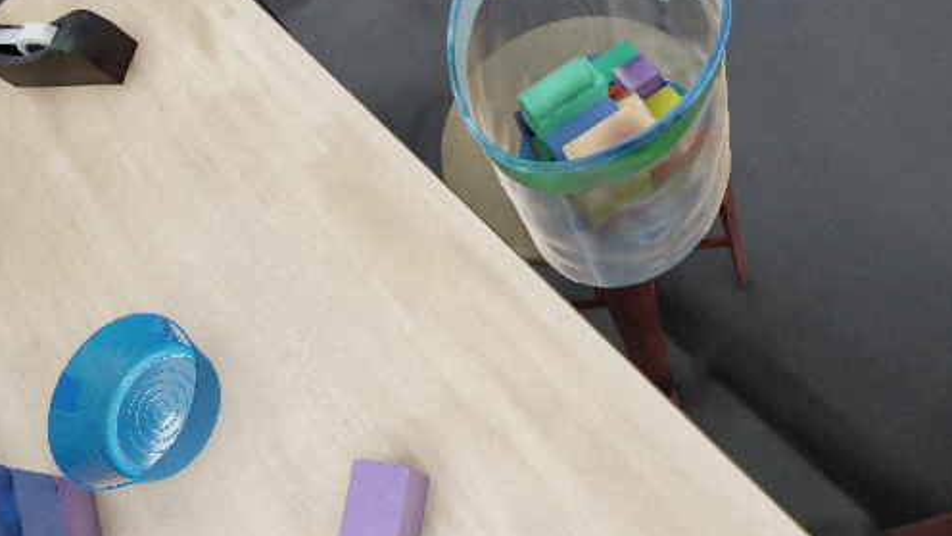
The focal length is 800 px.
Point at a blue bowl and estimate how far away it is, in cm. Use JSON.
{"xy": [96, 437], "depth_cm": 58.4}
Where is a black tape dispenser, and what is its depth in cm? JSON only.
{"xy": [75, 56], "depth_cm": 73.8}
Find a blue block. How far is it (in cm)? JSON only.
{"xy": [39, 510], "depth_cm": 51.8}
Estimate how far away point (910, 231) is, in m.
1.44
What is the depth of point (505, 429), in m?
0.51
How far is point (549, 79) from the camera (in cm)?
78.1
